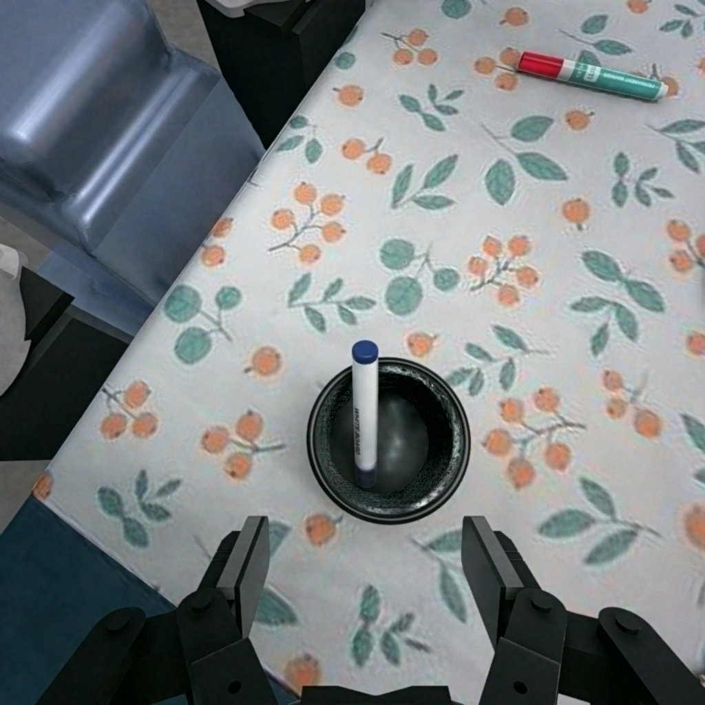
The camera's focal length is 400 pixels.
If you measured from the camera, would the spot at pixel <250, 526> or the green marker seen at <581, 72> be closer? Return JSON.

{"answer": "spot at pixel <250, 526>"}

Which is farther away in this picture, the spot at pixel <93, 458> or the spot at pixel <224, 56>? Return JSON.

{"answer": "spot at pixel <224, 56>"}

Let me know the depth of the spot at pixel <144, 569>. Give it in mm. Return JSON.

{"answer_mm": 296}

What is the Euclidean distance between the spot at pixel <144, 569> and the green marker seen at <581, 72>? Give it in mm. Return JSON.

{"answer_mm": 573}

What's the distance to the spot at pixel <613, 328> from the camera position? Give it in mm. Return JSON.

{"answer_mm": 339}

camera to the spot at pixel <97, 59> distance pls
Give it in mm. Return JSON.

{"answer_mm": 385}

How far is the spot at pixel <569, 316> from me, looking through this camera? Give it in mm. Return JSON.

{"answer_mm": 341}

